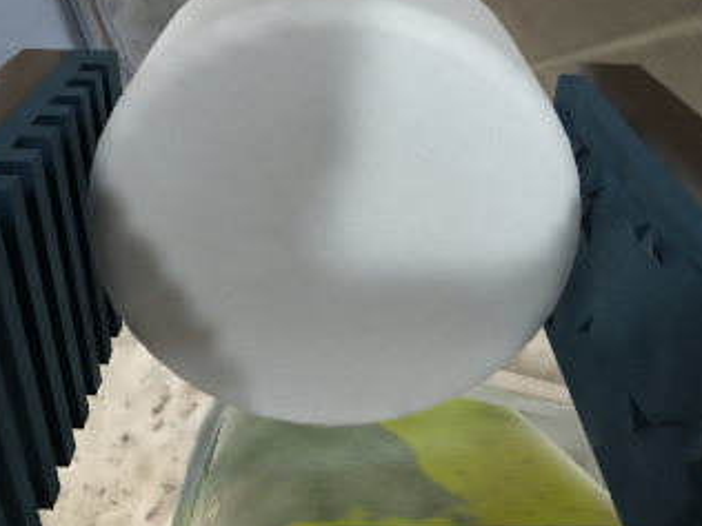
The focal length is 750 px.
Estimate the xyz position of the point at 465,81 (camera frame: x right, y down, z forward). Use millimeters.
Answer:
(8, -13, 53)

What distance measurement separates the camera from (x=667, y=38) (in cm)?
22.5

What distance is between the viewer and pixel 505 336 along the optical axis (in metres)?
0.065

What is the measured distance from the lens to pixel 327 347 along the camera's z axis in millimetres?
65

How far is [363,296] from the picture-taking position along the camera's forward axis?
63 millimetres

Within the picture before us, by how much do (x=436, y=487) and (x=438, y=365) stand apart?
0.735 feet

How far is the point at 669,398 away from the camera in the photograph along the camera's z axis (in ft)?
0.152

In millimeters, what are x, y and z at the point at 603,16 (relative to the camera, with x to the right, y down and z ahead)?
(80, -79, 242)

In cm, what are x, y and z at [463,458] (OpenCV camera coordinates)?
(4.5, 7.8, 30.5)

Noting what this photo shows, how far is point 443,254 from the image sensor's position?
6.1cm

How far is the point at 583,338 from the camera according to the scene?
0.062 m

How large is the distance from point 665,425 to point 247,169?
0.110ft

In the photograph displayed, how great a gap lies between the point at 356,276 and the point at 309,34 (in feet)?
0.066

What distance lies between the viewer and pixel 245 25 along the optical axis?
5.1cm

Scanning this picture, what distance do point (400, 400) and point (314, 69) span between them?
0.104ft

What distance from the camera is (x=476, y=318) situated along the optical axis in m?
0.064
